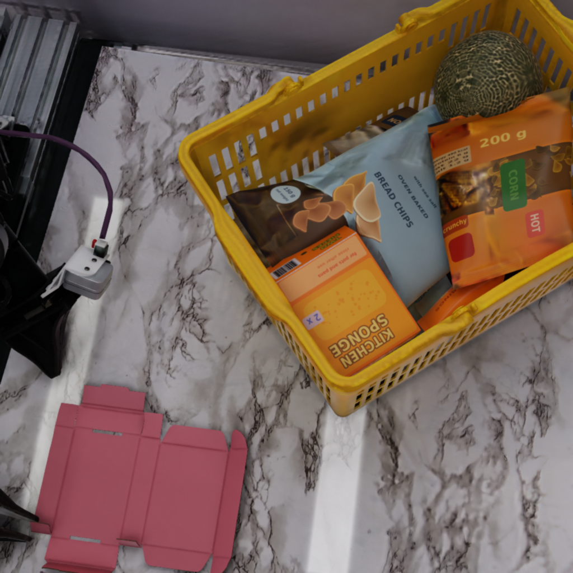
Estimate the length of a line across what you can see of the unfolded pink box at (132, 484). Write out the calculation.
True size ≈ 22.5 cm
Opposite edges: (44, 471), (240, 502)
Apparent size = √((240 − 44)² + (502 − 471)²) = 198 px
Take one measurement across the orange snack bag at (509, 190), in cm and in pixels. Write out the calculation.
True size ≈ 17.4 cm
Opposite edges: (499, 114), (521, 268)
Apparent size = √((521 − 499)² + (268 − 114)²) = 156 px
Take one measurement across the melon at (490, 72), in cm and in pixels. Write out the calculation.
True size ≈ 11.7 cm
Opposite edges: (433, 92), (536, 57)
Apparent size = √((536 − 433)² + (92 − 57)²) = 109 px
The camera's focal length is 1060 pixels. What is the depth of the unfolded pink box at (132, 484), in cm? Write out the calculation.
Distance = focal length × true size / apparent size = 1060 × 22.5 / 198 = 120.5 cm
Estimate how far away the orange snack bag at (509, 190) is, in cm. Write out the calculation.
Distance = focal length × true size / apparent size = 1060 × 17.4 / 156 = 118.2 cm
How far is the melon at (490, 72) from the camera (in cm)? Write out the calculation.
Distance = focal length × true size / apparent size = 1060 × 11.7 / 109 = 113.8 cm
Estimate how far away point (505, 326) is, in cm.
126.7
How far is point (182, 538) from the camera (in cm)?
117.0
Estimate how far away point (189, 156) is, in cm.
108.3
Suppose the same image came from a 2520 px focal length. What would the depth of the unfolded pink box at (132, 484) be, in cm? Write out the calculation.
Distance = focal length × true size / apparent size = 2520 × 22.5 / 198 = 286.4 cm
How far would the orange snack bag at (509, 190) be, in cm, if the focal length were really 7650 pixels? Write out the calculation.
Distance = focal length × true size / apparent size = 7650 × 17.4 / 156 = 853.3 cm
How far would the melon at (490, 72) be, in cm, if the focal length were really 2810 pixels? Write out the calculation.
Distance = focal length × true size / apparent size = 2810 × 11.7 / 109 = 301.6 cm
